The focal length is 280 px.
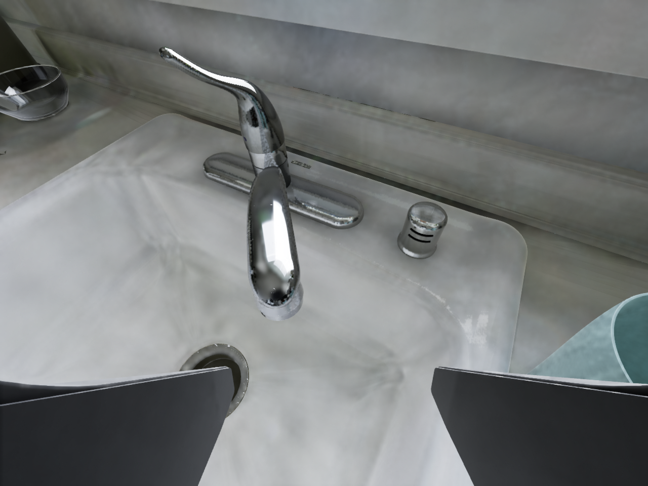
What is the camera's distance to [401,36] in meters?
0.292

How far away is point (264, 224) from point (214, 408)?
9.5 cm

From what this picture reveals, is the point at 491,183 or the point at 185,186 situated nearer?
the point at 491,183

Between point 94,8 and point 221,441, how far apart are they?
2.534ft

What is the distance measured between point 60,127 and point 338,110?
539 mm

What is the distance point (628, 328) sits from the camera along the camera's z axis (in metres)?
0.184

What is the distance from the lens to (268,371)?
430 mm

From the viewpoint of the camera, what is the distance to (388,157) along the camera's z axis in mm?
404

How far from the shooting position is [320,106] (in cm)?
39.9

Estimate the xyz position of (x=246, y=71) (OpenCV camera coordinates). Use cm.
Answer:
(-12.4, -27.6, 44.7)

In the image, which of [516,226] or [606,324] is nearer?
[606,324]

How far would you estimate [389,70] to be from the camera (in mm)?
339

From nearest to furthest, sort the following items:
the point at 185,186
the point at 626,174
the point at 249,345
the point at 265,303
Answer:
the point at 265,303 < the point at 626,174 < the point at 185,186 < the point at 249,345

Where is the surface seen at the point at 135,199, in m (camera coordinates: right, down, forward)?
(-0.318, -0.074, 0.469)

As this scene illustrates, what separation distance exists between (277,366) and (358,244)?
243 mm

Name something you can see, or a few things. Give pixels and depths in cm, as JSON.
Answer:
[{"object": "faucet handle", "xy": [265, 117], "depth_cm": 29.1}, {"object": "faucet spout", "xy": [270, 284], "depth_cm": 13.2}, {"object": "glass bowl", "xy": [49, 92], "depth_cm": 51.8}, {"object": "chrome air gap cap", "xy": [415, 238], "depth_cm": 29.7}]

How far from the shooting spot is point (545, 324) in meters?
0.278

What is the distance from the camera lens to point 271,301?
131mm
